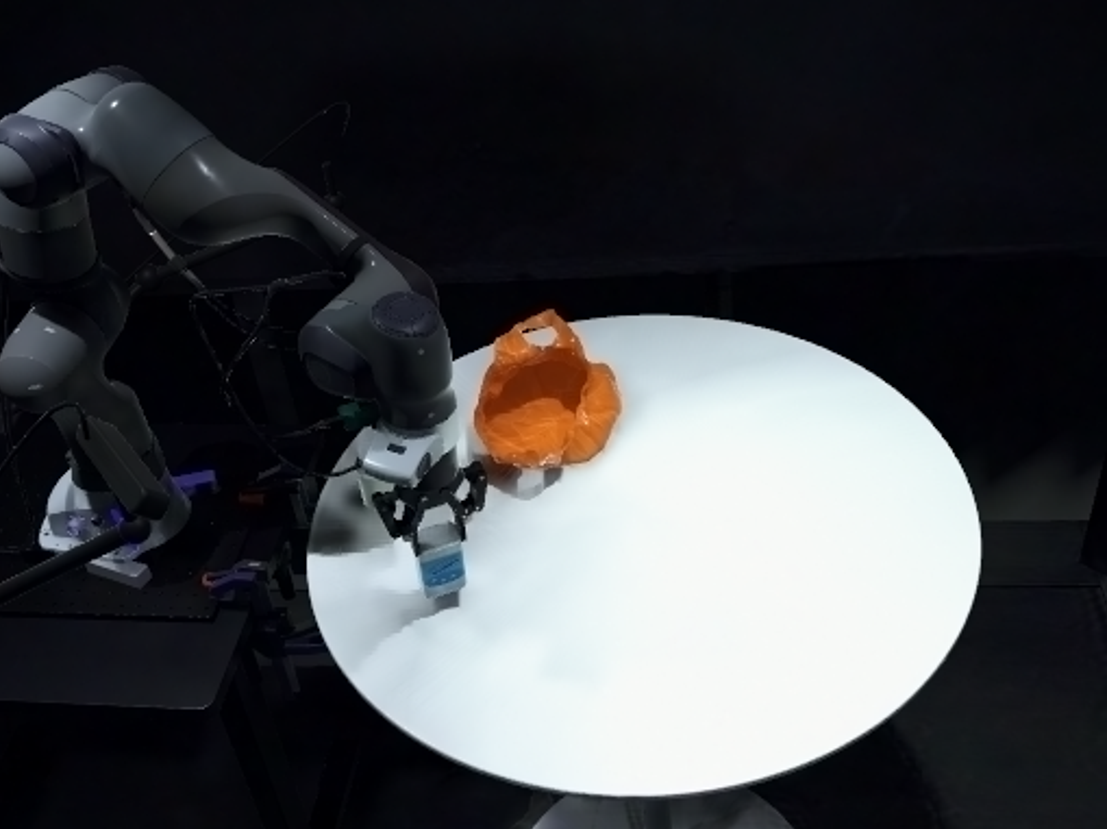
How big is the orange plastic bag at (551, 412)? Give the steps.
True size ≈ 20.6 cm
Opposite edges: (493, 352), (594, 456)
Size in pixels = √((594 - 493)² + (456 - 352)²) = 145 px
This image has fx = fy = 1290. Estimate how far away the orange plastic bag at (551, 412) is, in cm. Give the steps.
Depth = focal length × true size / size in pixels = 1290 × 20.6 / 145 = 183.3 cm
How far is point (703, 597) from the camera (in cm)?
163.2
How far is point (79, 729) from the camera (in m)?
2.938
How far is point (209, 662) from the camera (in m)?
1.736
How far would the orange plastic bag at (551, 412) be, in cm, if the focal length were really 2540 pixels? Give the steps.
Depth = focal length × true size / size in pixels = 2540 × 20.6 / 145 = 360.9 cm
